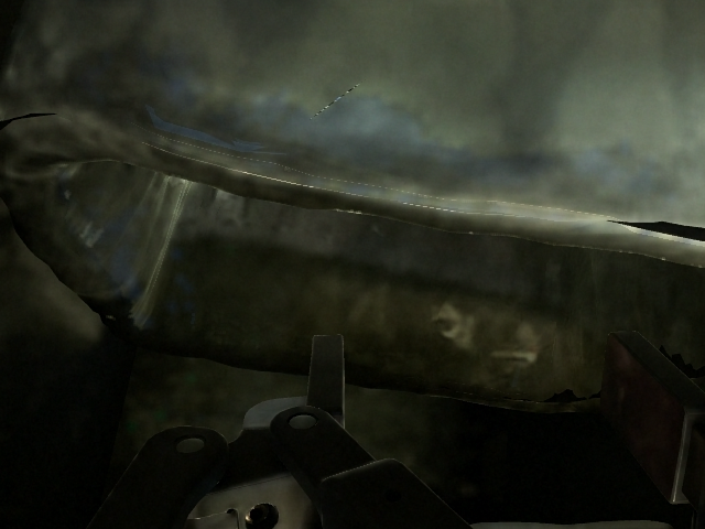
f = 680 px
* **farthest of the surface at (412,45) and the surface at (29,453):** surface at (29,453)
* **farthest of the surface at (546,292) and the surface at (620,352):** surface at (546,292)
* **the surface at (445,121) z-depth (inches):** 8
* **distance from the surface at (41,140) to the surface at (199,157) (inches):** 2
